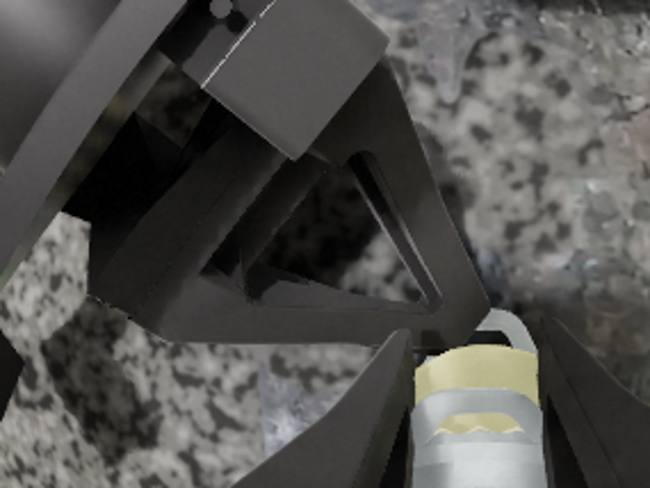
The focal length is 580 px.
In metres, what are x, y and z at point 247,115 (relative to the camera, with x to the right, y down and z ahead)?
(-0.009, -0.015, 0.066)

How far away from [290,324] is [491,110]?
0.261ft

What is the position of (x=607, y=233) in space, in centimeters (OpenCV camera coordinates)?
(7.4, -0.1, 14.1)

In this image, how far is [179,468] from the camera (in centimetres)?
17.2

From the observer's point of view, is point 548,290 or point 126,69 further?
point 548,290

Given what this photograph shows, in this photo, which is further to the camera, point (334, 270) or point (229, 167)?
point (334, 270)

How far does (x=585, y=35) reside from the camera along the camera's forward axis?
142 mm

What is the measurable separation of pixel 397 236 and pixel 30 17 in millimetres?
87

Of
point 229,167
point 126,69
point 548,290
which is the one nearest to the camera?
point 126,69

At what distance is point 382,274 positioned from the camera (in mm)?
156

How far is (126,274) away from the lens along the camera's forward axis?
99mm

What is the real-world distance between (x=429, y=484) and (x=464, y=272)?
4.9cm

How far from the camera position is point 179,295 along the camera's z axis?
0.101 meters

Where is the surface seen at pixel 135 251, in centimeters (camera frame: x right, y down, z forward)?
(-3.3, 0.2, 9.7)

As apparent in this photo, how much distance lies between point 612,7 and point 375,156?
93 millimetres

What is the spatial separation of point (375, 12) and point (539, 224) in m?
0.076

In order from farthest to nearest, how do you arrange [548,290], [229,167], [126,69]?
[548,290]
[229,167]
[126,69]

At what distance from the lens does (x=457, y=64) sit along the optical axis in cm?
15.1

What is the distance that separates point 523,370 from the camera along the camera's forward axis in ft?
0.353

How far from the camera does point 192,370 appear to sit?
0.170 m

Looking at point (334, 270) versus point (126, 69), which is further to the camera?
point (334, 270)

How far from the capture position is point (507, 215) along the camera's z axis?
14.7 centimetres
